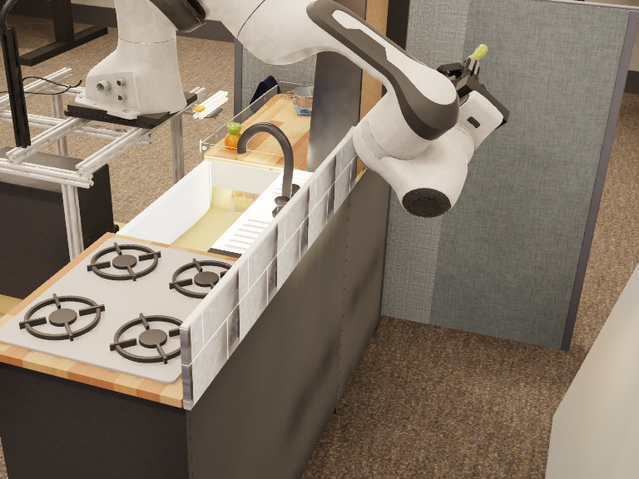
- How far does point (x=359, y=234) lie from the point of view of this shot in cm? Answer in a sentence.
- Relative to the camera, point (x=359, y=234) sits at a depth of 161 cm.
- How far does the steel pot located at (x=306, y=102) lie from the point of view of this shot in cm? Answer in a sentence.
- Relative to the camera, the steel pot located at (x=306, y=102) sits at a depth of 173 cm.
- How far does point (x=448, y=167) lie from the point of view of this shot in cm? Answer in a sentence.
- Relative to the camera, point (x=448, y=167) sits at a depth of 120 cm.
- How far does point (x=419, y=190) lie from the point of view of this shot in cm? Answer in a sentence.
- Relative to the camera, point (x=419, y=190) sits at a depth of 118 cm.
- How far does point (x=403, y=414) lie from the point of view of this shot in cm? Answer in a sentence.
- Relative to the camera, point (x=403, y=414) sits at a depth of 172 cm.
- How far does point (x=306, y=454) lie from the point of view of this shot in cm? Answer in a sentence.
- Relative to the camera, point (x=306, y=454) sits at a depth of 153 cm.
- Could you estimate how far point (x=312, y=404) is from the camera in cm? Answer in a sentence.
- The estimated depth of point (x=312, y=404) from the camera is 150 cm.
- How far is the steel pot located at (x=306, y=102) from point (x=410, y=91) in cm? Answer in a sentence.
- Measured point to point, the steel pot located at (x=306, y=102) and point (x=410, y=91) are 63 cm apart.
